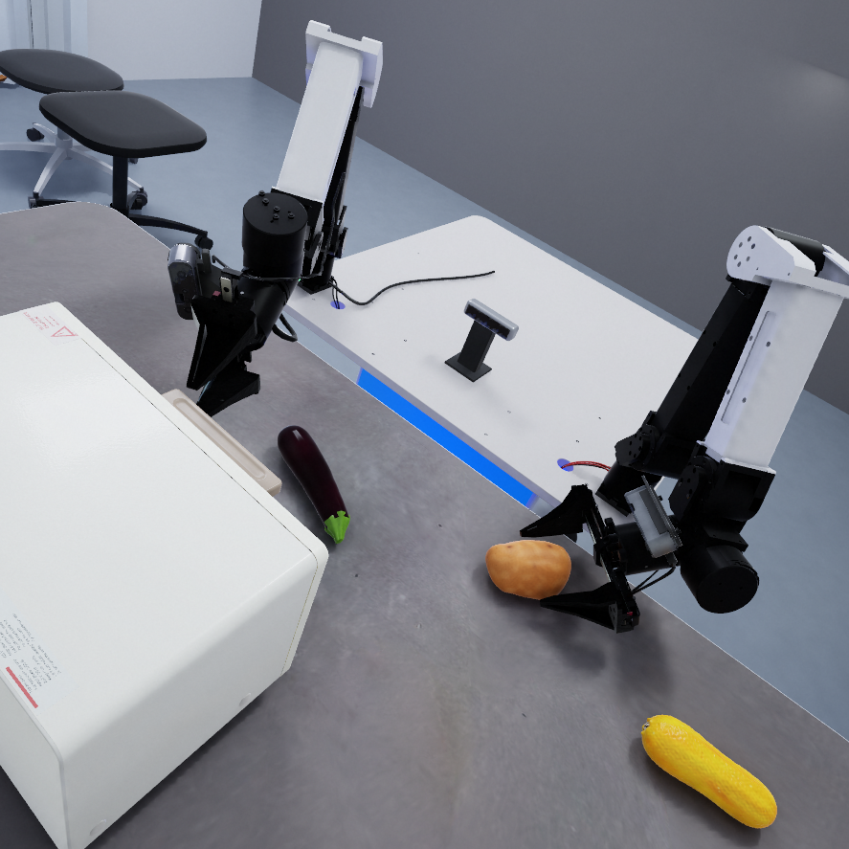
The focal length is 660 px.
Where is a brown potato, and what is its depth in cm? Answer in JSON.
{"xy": [515, 572], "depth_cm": 72.9}
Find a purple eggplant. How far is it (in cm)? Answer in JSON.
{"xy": [310, 476], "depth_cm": 76.4}
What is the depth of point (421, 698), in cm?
63.3
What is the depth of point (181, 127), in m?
2.27
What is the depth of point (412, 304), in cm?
118.3
